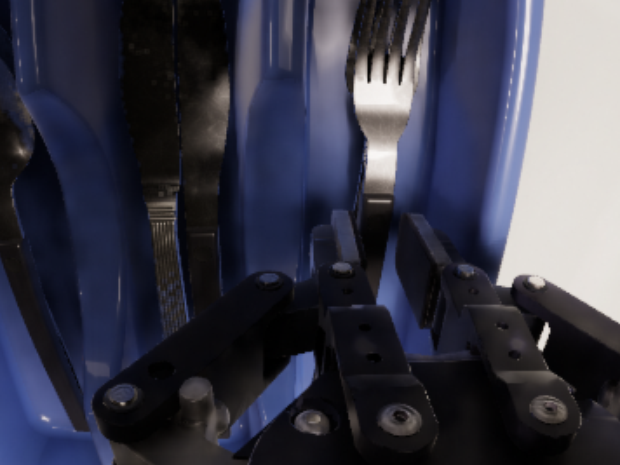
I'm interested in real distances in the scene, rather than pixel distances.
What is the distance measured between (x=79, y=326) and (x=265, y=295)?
5.02 inches

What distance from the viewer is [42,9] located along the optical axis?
105 mm

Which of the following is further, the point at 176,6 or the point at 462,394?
the point at 176,6

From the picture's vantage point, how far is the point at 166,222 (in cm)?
17.3

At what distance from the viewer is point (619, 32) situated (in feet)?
0.547

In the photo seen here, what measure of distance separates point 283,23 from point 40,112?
2.93 inches

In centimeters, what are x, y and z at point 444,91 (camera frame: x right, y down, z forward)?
(4.7, -4.8, 16.1)

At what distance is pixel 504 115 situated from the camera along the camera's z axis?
13.0cm

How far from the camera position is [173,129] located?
0.527 ft

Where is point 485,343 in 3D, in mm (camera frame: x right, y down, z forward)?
(34, 22, 90)

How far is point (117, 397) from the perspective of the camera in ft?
0.250

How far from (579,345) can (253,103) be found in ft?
0.350

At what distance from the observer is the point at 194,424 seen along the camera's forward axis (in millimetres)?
82

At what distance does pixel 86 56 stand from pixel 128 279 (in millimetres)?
88

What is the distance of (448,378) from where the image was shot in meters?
0.088

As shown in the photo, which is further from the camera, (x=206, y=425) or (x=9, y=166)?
(x=9, y=166)

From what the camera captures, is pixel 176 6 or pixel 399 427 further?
pixel 176 6
